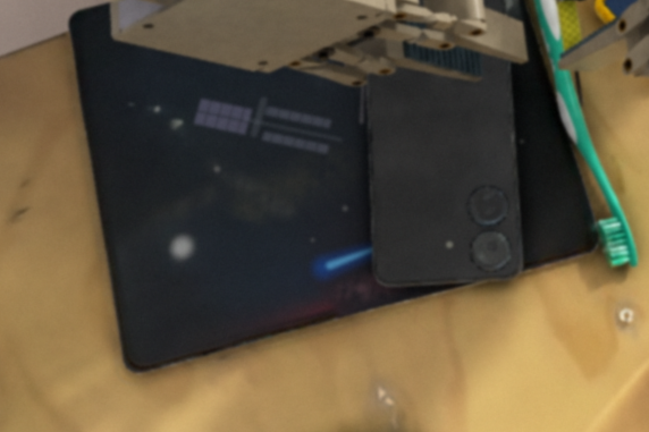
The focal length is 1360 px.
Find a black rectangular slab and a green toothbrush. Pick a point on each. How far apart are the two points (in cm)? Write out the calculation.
Black rectangular slab: pixel (432, 169), depth ~ 73.8 cm
Green toothbrush: pixel (620, 252), depth ~ 72.3 cm
Difference across the image ~ 10.9 cm
Depth difference = 73.8 - 72.3 = 1.5 cm
Distance = sqrt(difference across the image**2 + depth difference**2) = sqrt(10.9**2 + 1.5**2) = 11.0 cm
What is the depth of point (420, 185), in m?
0.74
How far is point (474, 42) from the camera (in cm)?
62.2
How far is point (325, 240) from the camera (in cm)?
73.9
